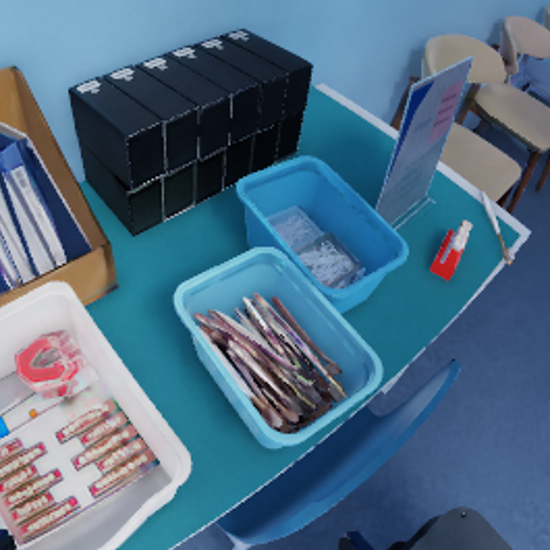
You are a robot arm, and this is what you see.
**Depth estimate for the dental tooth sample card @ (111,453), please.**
20.7 inches.

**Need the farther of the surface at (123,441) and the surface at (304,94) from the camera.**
The surface at (304,94).

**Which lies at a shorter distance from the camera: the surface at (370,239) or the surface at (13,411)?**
The surface at (13,411).

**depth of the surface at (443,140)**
31.0 inches.

